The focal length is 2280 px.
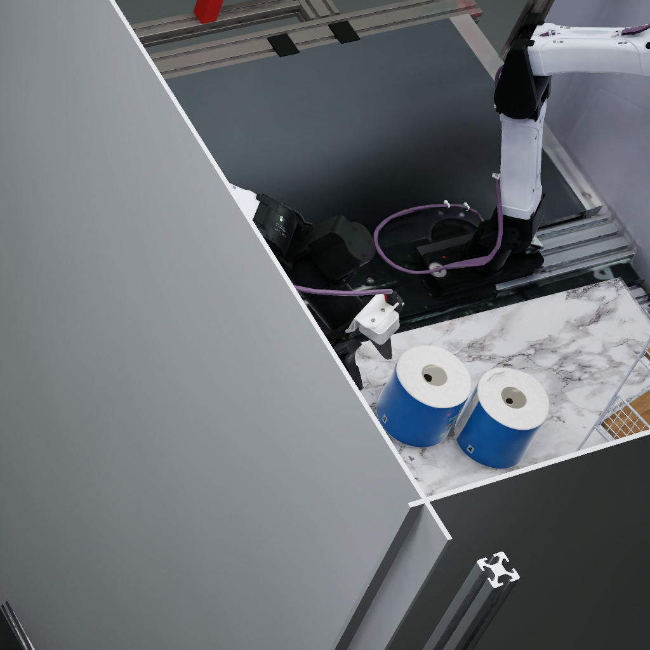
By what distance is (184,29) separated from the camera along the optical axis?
12.144 ft

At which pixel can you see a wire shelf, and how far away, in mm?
(638, 414), 3014 mm

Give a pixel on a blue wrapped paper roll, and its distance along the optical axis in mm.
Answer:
(421, 404), 3219 mm

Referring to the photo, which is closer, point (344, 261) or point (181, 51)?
point (344, 261)

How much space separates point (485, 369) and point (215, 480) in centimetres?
109.6

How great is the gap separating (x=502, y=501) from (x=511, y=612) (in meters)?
0.286

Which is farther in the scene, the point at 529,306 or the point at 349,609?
the point at 529,306

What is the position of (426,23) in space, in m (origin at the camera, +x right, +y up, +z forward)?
(0.172, 0.511, 3.870)

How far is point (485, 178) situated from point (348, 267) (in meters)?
0.768

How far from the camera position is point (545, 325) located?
3516 mm

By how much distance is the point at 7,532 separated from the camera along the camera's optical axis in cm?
293.3

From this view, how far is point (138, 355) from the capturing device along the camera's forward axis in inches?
97.65

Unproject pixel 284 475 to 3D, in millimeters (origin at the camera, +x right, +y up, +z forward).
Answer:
(-41, -149, 2263)

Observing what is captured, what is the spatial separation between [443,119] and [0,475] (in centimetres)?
115.7

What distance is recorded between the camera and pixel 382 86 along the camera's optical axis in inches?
147.38

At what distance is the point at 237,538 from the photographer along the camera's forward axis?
2.384m

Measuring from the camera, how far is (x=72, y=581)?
2.797 metres

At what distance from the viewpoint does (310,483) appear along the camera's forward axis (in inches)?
87.46

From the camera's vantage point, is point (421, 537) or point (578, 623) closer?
point (421, 537)
